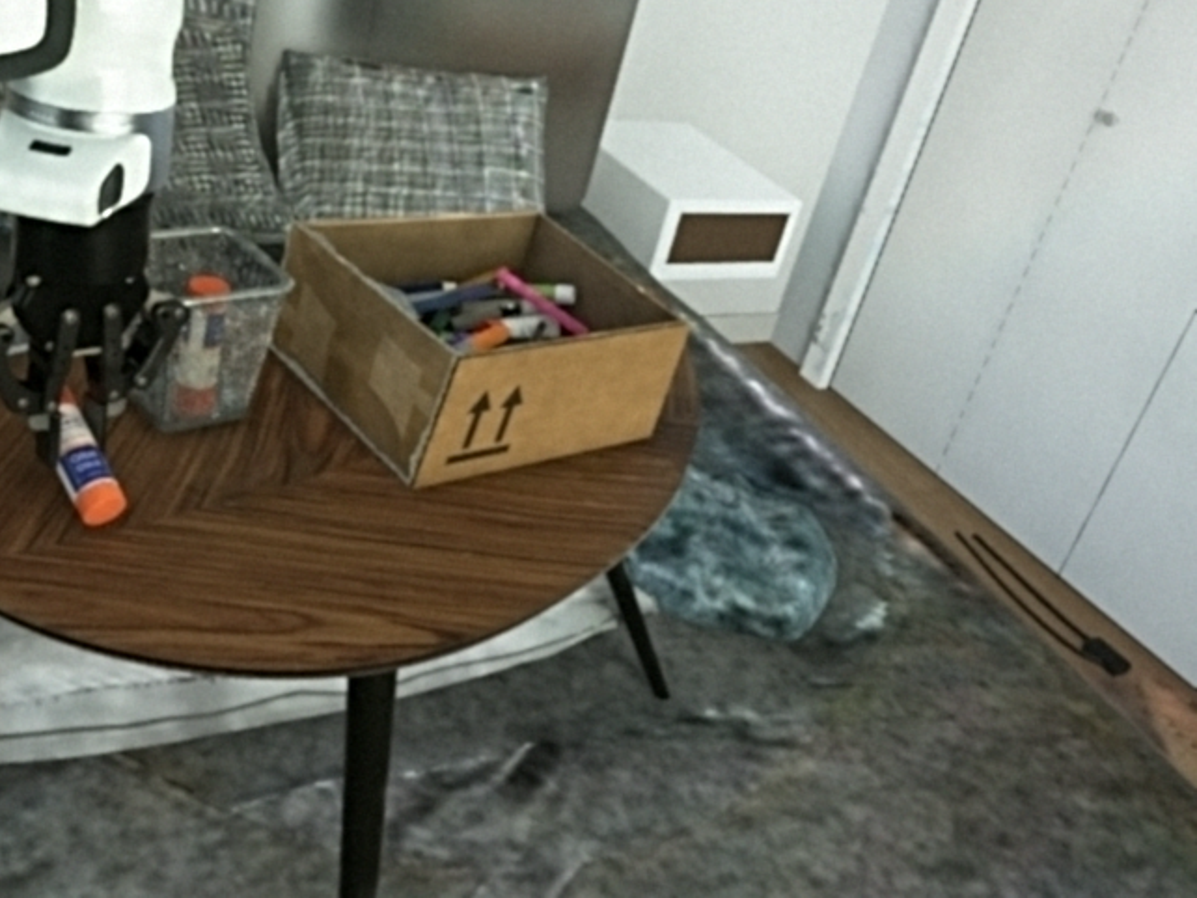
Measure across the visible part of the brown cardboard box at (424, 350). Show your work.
True size ≈ 30.3 cm
Edges: (279, 356), (686, 340)
Size in pixels = √((686 − 279)² + (356 − 340)²) = 407 px
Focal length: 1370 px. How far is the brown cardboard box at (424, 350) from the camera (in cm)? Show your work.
Distance from the camera = focal length × true size ÷ size in pixels = 1370 × 30.3 ÷ 407 = 102.0 cm
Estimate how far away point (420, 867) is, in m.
1.294
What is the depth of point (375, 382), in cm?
94.6
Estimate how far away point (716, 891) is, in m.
1.349
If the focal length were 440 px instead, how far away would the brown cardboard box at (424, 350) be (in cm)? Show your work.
Distance from the camera = focal length × true size ÷ size in pixels = 440 × 30.3 ÷ 407 = 32.8 cm
